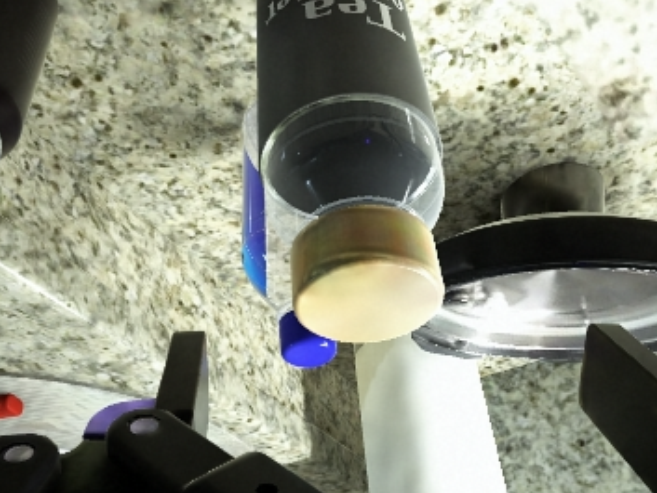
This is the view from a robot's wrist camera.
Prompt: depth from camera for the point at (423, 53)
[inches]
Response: 16.8

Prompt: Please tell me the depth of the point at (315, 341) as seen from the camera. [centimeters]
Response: 34.2

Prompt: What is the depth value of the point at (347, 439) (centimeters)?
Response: 70.6

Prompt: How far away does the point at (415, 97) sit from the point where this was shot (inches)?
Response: 9.9

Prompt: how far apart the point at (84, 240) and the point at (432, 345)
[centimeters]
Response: 30.7

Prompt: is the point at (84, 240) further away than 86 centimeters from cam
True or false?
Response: False

